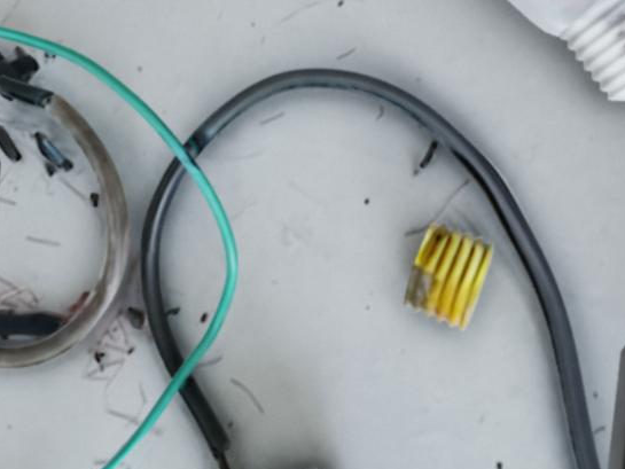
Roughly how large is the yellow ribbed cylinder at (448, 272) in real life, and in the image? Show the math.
True size: about 2.5 cm
Edges: (433, 315), (463, 234)
Size in the image = sqrt((463 - 433)^2 + (315 - 234)^2) = 86 px
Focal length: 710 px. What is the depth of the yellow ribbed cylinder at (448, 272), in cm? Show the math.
Depth = focal length * true size / size in the image = 710 * 2.5 / 86 = 20.6 cm
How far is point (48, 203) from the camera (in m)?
0.26
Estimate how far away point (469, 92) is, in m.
0.23
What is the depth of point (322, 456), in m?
0.23
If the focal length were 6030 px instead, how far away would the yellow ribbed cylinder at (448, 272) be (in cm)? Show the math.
Depth = focal length * true size / size in the image = 6030 * 2.5 / 86 = 175.3 cm
